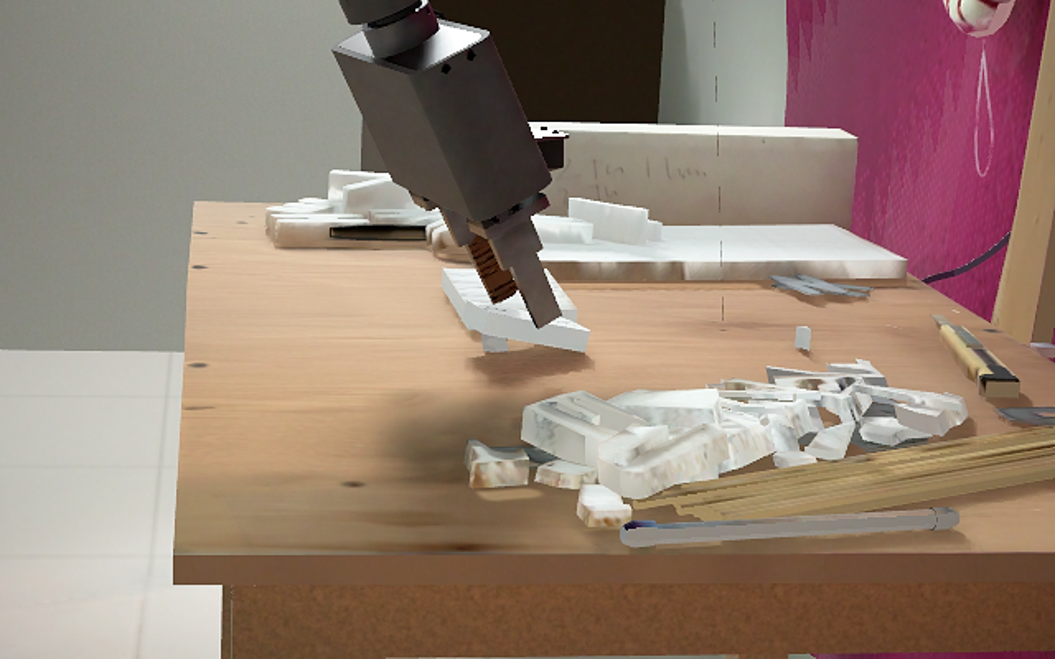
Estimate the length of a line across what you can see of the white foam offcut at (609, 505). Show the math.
Real size ≈ 2.1 cm
Edge pixels: (576, 505), (629, 505)
Size in the image = 629 - 576 = 53 px
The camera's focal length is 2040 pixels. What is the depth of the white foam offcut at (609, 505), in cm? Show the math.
Distance = focal length * real size / size in the image = 2040 * 2.1 / 53 = 80.8 cm
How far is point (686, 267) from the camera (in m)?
1.321
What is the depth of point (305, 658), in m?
0.829
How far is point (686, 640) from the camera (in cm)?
85.2
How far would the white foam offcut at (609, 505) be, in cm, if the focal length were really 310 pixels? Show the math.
Distance = focal length * real size / size in the image = 310 * 2.1 / 53 = 12.3 cm
